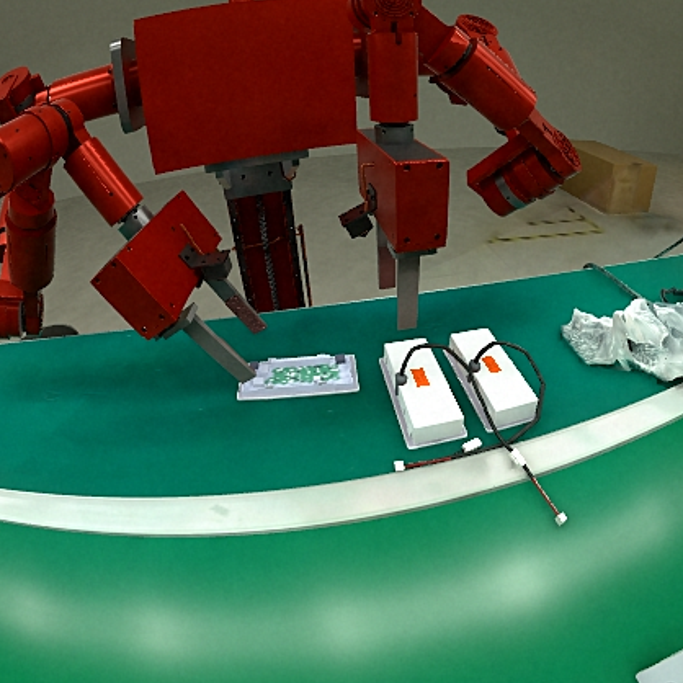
Determine whether point [325, 267] or the white housing @ [424, 388] is closer to the camera.
The white housing @ [424, 388].
need distance the white housing @ [424, 388] to point [325, 267]
1.974 m.
What distance separates point [175, 608] from the camera?
0.274 m.
Quick one: depth of the cable @ [517, 459]?
0.344 m.
So how far away from us is point [469, 347] in this picture?
0.459 m.
